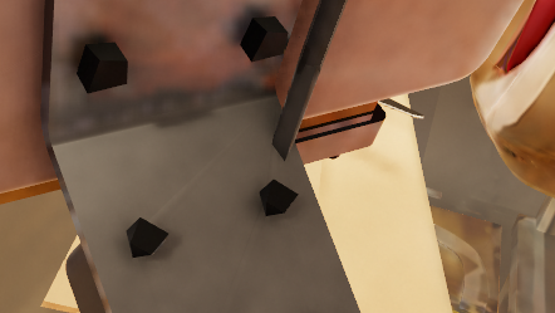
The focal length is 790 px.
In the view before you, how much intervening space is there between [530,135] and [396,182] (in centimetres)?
8.0

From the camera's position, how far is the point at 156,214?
0.081 metres

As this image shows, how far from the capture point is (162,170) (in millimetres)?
83

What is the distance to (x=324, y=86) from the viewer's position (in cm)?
10.5

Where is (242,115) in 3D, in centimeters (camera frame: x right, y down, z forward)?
(-0.4, -0.5, 9.0)

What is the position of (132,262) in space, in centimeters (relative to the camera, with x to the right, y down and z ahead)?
(-1.5, 1.1, 7.8)

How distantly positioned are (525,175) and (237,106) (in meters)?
0.413

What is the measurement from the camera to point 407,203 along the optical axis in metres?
0.437

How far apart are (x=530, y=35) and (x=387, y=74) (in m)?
0.364

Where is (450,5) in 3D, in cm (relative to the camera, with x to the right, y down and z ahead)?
(2.3, -2.0, 10.7)

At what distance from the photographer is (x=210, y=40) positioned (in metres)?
0.082

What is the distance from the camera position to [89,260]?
78mm

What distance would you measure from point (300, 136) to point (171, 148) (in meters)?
0.039

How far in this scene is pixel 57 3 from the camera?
6.8cm

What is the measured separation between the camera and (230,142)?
0.088m

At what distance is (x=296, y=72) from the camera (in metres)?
0.090
